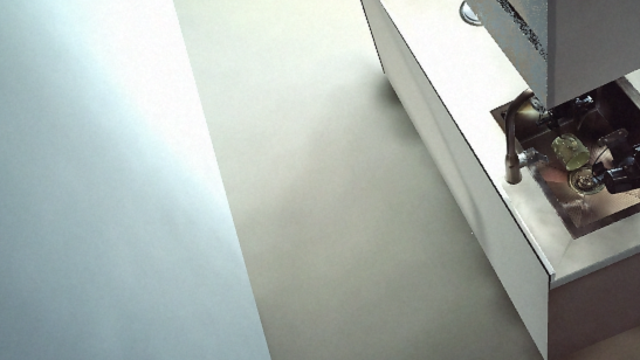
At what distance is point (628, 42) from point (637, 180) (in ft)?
2.394

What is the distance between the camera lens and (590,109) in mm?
2115

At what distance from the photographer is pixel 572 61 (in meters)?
0.947

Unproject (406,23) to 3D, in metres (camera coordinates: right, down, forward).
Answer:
(0.320, -0.576, 2.287)

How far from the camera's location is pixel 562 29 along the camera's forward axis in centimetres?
88.2

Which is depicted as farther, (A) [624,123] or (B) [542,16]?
(A) [624,123]

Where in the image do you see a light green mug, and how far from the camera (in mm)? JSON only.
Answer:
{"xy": [572, 159], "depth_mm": 2049}

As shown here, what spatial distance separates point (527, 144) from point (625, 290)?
1.804 ft

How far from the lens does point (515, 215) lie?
5.675 feet

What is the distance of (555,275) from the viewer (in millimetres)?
1631

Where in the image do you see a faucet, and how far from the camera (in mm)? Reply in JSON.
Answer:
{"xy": [515, 167], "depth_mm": 1768}

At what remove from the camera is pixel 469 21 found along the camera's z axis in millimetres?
2202

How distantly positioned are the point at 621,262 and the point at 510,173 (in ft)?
1.230

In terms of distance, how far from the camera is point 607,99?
2.017 m

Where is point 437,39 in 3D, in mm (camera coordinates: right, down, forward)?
(416, -501, 2207)

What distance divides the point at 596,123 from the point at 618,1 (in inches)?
52.08

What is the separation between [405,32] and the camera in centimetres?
226.8

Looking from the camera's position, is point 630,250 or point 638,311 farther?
point 638,311

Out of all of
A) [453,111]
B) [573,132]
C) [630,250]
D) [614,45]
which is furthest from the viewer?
[573,132]
